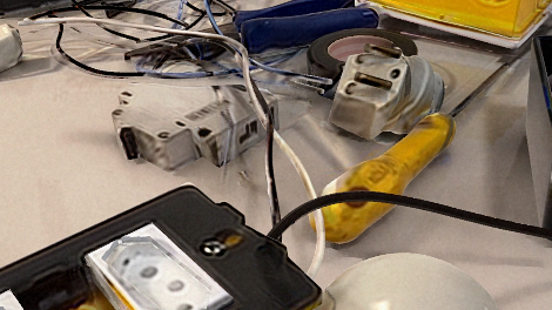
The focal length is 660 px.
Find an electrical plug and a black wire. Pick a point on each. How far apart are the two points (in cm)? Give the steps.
Electrical plug: at (406, 87), depth ≈ 31.7 cm
Black wire: at (304, 209), depth ≈ 21.9 cm
Offset across the image ≈ 8.6 cm
Depth offset = 31.7 − 21.9 = 9.8 cm
Total distance = √(offset across the image² + depth offset²) = √(8.6² + 9.8²) = 13.0 cm
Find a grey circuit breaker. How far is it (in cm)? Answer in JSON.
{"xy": [160, 136], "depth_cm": 32.4}
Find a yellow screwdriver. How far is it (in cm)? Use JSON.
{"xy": [386, 167], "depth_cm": 28.0}
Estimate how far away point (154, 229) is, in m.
0.200
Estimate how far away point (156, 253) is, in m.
0.195
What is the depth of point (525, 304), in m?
0.243
